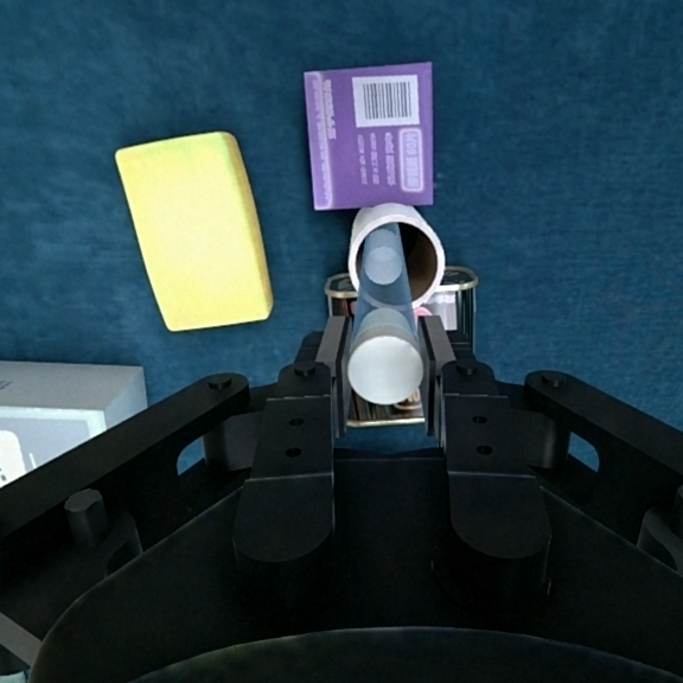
Question: how much to move the arm left or right and up or down so it lines up with the white cardboard roll
Reply in plain English.
Answer: 26 millimeters right and 3 millimeters up in the end effector's frame.

Question: Should the hand be moved left or right to match up with the yellow sponge at pixel (x=184, y=237)? Tell me briefly.
Answer: I'm going with left.

Question: Can you confirm the jaws are lined up with the purple box at pixel (x=374, y=148) to within 40 millimeters?
Answer: No.

